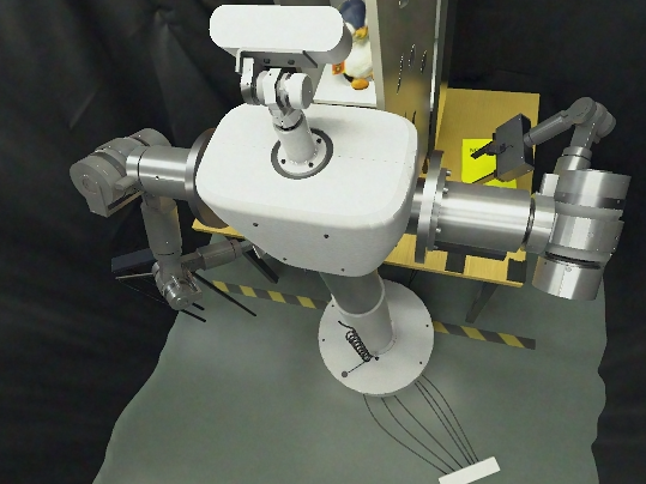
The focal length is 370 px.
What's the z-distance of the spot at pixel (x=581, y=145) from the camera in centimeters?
86.1 centimetres.
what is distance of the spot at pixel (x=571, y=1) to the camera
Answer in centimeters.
116.9 centimetres.
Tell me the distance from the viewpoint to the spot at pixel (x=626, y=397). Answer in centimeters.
138.9 centimetres.
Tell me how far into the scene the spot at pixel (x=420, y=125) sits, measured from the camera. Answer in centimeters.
98.7 centimetres.
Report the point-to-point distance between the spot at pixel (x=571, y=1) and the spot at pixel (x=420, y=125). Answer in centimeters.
72.0 centimetres.
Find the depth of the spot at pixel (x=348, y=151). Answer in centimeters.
52.4 centimetres.
